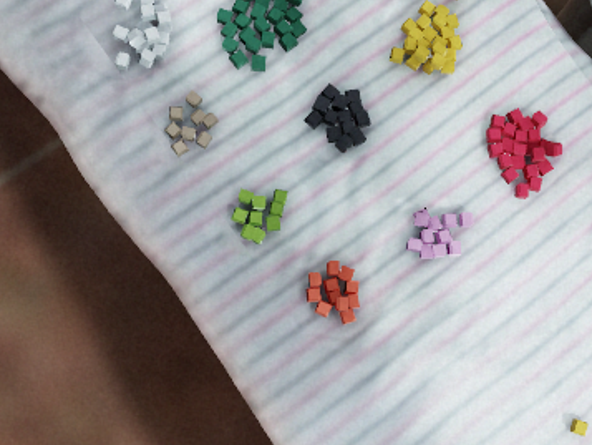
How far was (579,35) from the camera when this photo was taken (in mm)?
1077

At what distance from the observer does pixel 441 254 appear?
73.9 cm

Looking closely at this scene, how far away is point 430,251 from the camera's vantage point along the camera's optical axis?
2.431 feet

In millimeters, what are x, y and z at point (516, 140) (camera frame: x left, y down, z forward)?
(-168, -63, 759)

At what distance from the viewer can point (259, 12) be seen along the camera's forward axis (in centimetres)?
76.7

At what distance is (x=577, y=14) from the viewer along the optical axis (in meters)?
1.06

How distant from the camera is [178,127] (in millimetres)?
749

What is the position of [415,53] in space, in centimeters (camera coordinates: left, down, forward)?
(-9.1, -12.8, 76.0)

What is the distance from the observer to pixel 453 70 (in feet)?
2.52

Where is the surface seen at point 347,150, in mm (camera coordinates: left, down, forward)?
(-39, -55, 758)

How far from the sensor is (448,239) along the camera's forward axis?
742 mm

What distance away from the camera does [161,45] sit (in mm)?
755
